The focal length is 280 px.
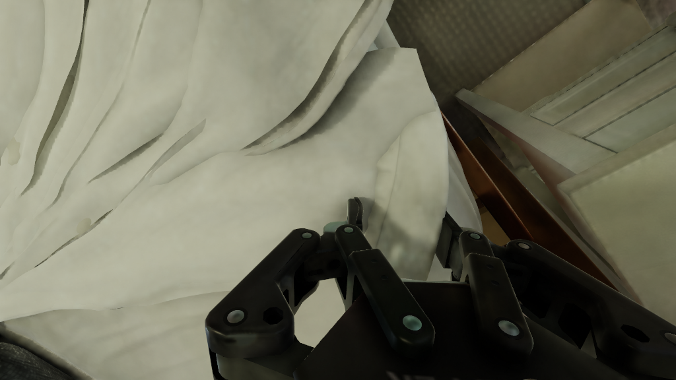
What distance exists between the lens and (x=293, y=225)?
0.601 feet

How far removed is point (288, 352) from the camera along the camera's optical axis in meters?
0.077

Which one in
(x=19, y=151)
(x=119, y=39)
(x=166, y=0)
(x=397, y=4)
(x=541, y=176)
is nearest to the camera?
(x=166, y=0)

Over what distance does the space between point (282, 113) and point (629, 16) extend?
0.815 meters

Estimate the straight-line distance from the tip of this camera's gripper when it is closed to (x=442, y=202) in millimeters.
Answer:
35

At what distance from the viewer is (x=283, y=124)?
0.528 ft

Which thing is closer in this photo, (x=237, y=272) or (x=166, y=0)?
(x=166, y=0)

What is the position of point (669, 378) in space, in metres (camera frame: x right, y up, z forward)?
(0.088, -0.050, 0.074)

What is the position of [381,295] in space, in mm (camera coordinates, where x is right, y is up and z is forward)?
(13, -31, 81)

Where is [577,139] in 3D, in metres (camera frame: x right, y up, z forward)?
(0.225, 0.048, 0.263)

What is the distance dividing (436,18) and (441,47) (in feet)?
0.241

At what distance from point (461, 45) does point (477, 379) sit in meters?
0.849

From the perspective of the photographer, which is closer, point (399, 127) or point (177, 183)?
point (399, 127)

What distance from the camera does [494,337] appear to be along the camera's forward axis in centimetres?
7.1

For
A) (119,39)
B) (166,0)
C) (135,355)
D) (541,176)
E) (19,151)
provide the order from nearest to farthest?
(166,0) < (119,39) < (19,151) < (135,355) < (541,176)

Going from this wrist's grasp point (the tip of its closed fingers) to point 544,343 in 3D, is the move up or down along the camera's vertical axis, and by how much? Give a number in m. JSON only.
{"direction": "down", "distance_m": 0.028}

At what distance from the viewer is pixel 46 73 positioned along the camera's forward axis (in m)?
0.186

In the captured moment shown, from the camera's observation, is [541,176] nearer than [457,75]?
Yes

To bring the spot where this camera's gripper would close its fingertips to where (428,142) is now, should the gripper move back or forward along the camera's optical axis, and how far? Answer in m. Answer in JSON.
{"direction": "back", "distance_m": 0.021}

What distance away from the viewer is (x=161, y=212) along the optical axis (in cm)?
19.9

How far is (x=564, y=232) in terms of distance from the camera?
36.3cm

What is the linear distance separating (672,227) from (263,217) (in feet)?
0.889

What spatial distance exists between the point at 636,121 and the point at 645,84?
0.066m

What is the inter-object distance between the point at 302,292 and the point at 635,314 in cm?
11.1

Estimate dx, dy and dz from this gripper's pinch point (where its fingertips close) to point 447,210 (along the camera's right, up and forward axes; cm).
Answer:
(6.1, -0.3, 6.6)

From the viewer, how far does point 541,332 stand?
81 mm

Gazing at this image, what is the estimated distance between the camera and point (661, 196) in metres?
0.178
